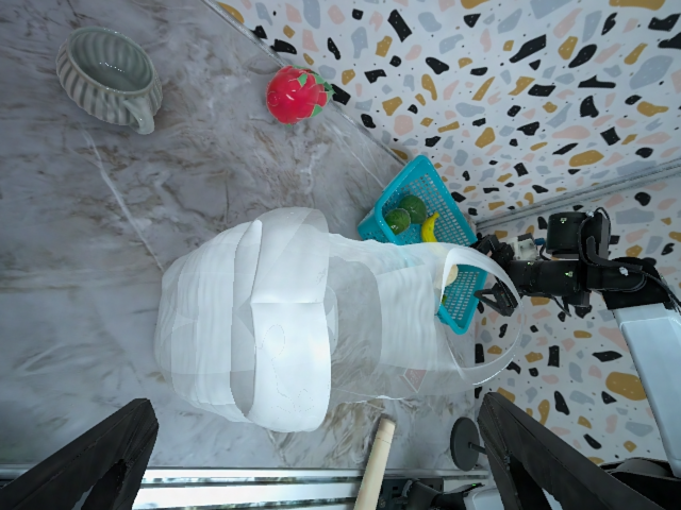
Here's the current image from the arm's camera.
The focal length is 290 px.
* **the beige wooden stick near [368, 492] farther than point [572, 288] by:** 70 mm
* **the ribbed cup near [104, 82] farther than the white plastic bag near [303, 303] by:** 255 mm
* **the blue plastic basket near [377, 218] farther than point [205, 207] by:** 82 mm
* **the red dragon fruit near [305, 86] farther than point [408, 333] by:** 96 mm
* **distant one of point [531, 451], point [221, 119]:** point [221, 119]
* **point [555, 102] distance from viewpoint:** 615 mm
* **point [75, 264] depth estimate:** 341 mm
